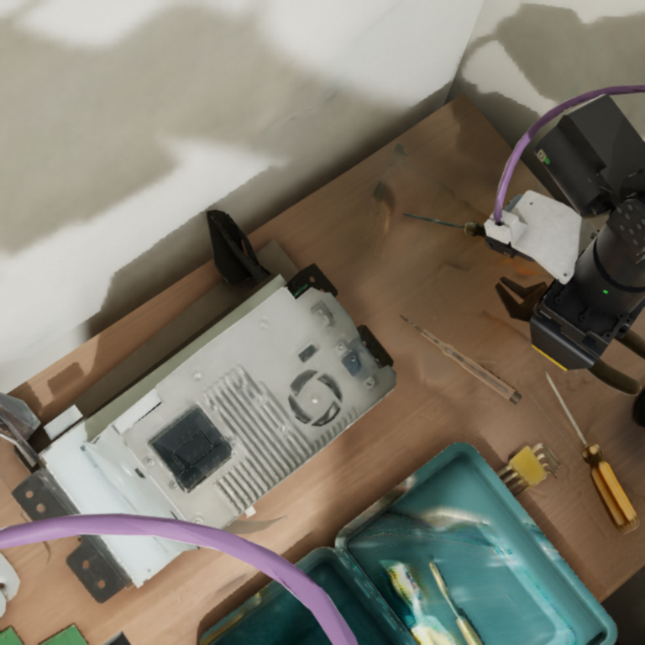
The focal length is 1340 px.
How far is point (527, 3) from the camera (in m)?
1.15
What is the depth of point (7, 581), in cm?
105.2
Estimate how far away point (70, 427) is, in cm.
110.0
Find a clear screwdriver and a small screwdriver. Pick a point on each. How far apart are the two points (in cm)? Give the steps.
Clear screwdriver: at (479, 369), depth ≈ 116.1 cm
Small screwdriver: at (475, 231), depth ≈ 120.7 cm
Difference in the image plane ≈ 12.3 cm
Depth difference = 120.7 − 116.1 = 4.6 cm
Total distance = √(difference in the image plane² + depth difference²) = √(12.3² + 4.6²) = 13.1 cm
